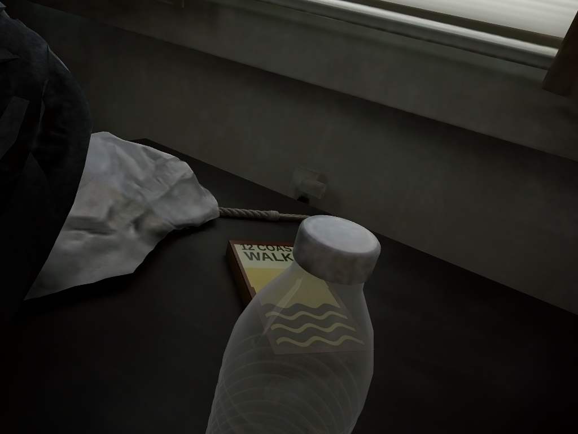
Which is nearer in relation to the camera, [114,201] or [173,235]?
[114,201]

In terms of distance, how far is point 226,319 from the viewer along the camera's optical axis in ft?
1.27

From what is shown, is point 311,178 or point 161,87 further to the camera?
point 161,87

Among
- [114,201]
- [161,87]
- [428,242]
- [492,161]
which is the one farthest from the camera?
[161,87]

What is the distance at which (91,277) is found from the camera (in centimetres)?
36.6

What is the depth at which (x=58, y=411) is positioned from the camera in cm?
26.6

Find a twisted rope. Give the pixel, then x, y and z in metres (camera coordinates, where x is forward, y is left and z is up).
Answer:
(274, 217), at (0.607, 0.023, 0.000)

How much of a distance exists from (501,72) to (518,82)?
1.54 inches

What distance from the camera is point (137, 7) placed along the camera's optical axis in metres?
1.09

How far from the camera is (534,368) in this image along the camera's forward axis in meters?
0.43

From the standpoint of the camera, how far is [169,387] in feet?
0.99

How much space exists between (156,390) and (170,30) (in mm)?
1023

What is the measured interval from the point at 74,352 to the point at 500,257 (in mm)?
956

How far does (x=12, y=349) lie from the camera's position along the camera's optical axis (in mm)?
300

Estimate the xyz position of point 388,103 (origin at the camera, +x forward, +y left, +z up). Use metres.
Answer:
(0.906, -0.226, 0.258)

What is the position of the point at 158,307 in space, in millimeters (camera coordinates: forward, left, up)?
(380, 124, -85)

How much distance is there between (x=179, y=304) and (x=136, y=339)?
6.0 cm

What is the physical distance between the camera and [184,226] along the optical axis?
502 millimetres
